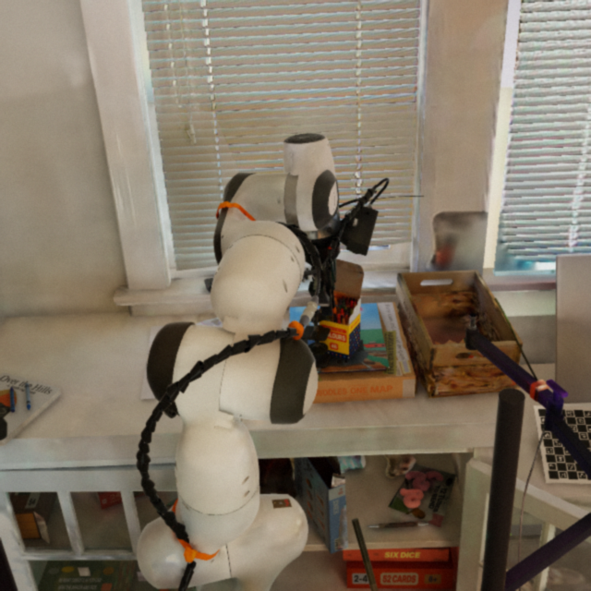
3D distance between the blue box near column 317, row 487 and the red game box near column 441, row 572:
1.6 ft.
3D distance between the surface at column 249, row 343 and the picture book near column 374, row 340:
2.6 ft.
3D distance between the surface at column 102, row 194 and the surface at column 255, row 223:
2.7 ft.
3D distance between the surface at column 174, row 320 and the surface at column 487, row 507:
2.7 ft.
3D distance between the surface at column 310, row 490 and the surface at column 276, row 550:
2.1 ft.
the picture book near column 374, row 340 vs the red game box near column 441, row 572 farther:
The red game box.
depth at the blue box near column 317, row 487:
5.8 ft.
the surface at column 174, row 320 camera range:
6.3 ft.
